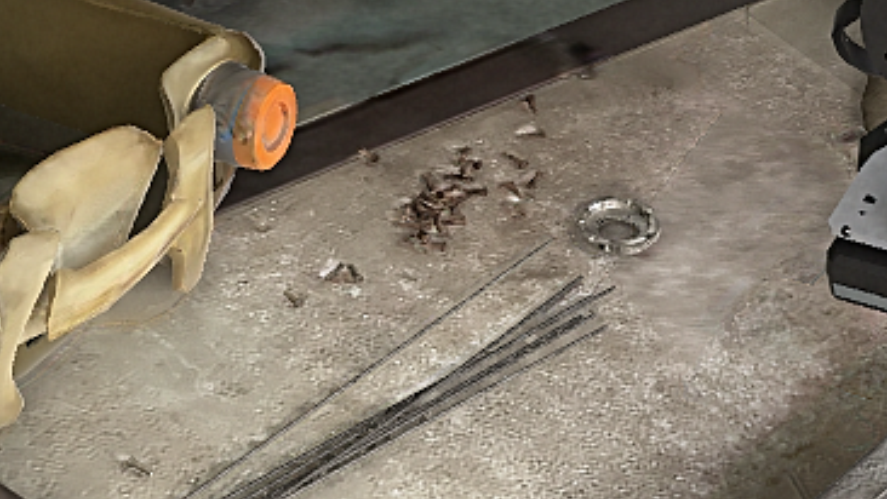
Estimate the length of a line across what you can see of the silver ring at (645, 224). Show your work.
Physical size ≈ 3.9 cm
Edges: (574, 221), (658, 231)
Apparent size = sqrt((658 - 574)^2 + (231 - 221)^2) = 85 px
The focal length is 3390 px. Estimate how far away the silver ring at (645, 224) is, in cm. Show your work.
Depth = focal length * physical size / apparent size = 3390 * 3.9 / 85 = 155.5 cm
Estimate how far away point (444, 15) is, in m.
1.723
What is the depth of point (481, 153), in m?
1.624
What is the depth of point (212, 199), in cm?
149.4
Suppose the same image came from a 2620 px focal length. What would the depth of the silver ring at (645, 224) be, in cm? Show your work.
Depth = focal length * physical size / apparent size = 2620 * 3.9 / 85 = 120.2 cm
